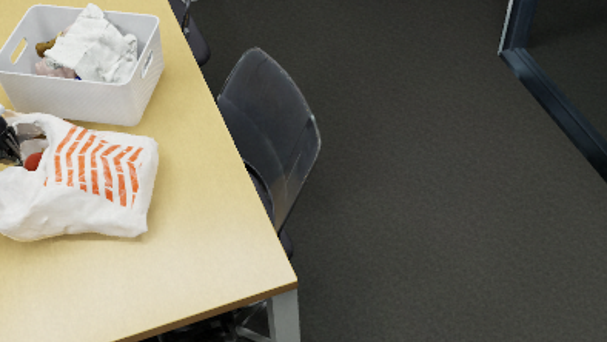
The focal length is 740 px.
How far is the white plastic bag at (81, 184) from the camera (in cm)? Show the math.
True size ≈ 36.0 cm
Endpoints: (0, 172), (150, 196)
Size in the image = sqrt((150 - 0)^2 + (196 - 172)^2) = 152 px
Distance from the camera = focal length * true size / size in the image = 740 * 36.0 / 152 = 175.3 cm
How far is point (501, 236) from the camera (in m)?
3.038
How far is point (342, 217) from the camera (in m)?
3.114
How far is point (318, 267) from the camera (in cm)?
296.1
